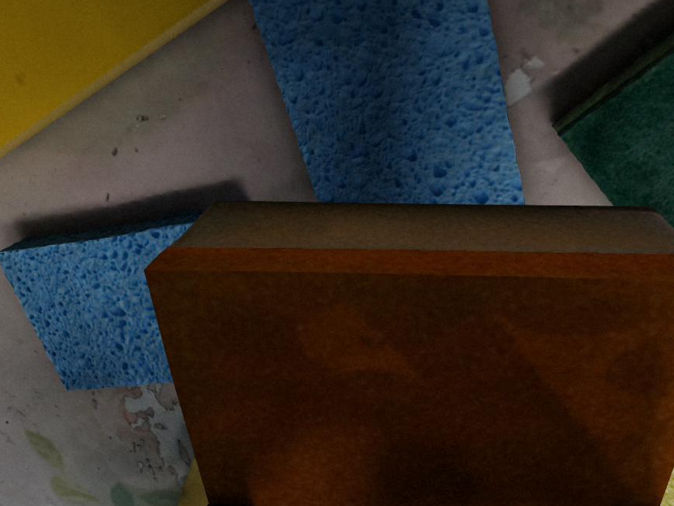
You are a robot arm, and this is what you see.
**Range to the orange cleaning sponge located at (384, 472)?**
0.073 metres

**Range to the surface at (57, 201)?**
0.235 metres

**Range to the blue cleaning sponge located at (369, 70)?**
0.158 metres

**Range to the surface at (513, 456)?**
0.067 metres

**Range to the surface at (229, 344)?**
0.065 metres

